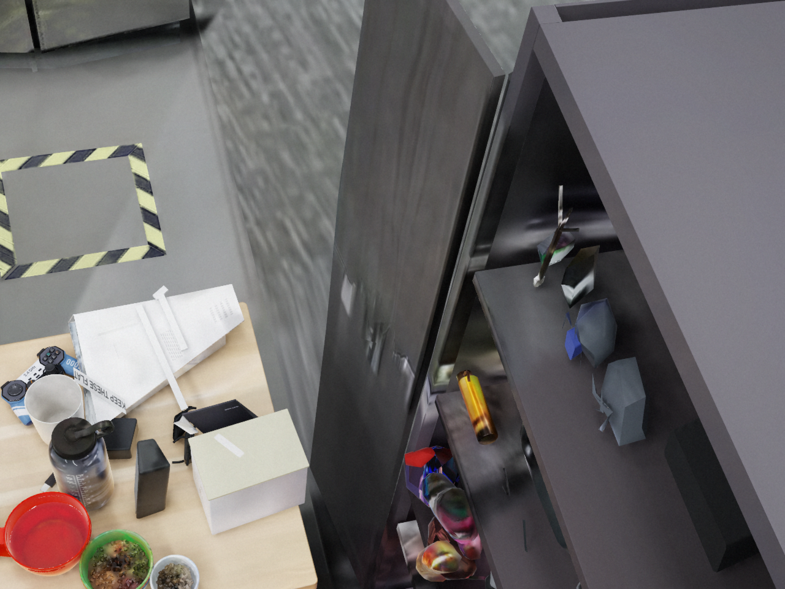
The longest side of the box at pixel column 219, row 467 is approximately 0.2 m.
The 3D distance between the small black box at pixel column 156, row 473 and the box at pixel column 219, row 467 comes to 0.1 m.
